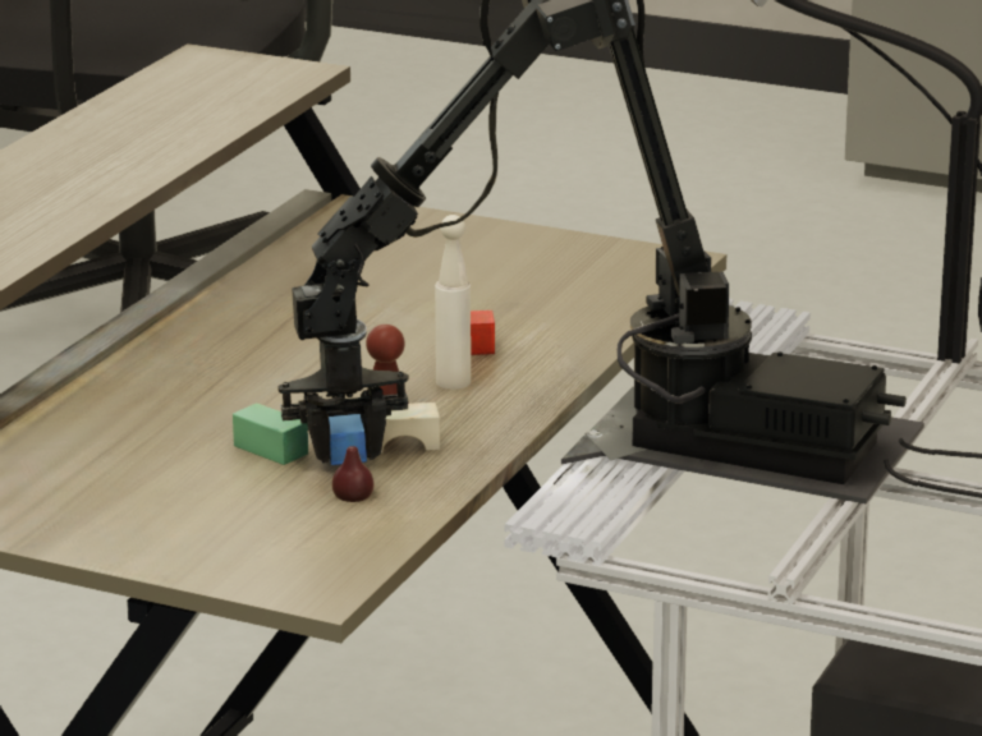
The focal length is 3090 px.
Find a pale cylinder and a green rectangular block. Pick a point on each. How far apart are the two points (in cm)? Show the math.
Pale cylinder: pixel (454, 362), depth ≈ 258.9 cm
Green rectangular block: pixel (270, 429), depth ≈ 245.7 cm
Difference in the image plane ≈ 15.5 cm
Depth difference = 258.9 − 245.7 = 13.2 cm
Total distance = √(difference in the image plane² + depth difference²) = √(15.5² + 13.2²) = 20.4 cm
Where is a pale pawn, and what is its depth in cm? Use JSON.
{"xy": [455, 277], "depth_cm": 256.5}
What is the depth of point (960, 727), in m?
2.592
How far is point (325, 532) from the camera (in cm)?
235.2
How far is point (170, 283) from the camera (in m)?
2.820
